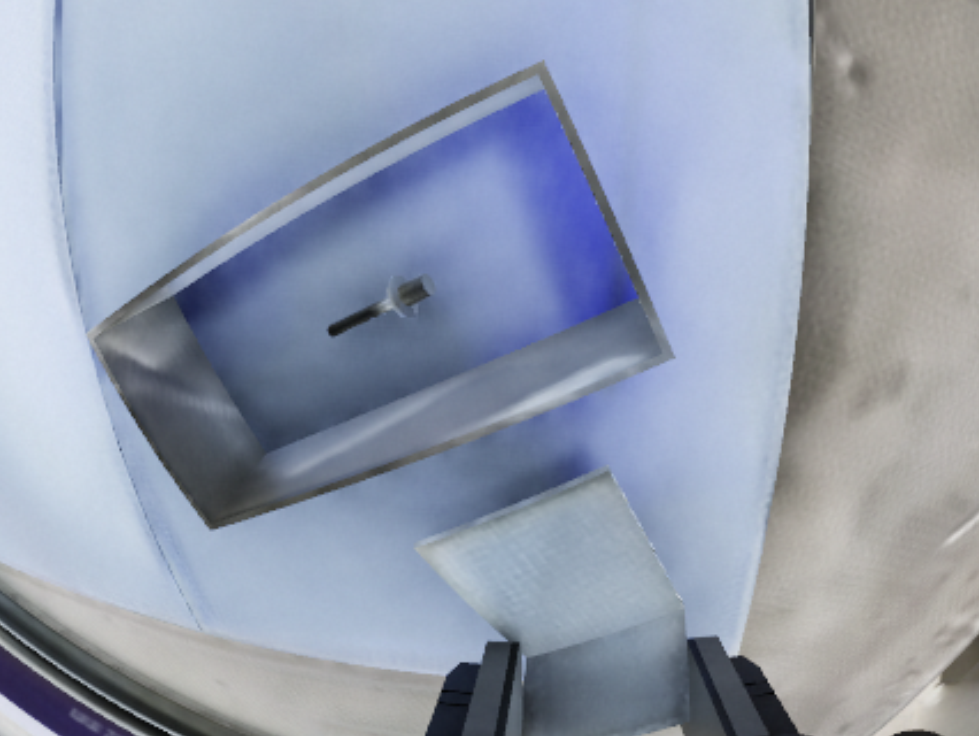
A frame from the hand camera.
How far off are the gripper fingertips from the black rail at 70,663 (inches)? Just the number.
9.5
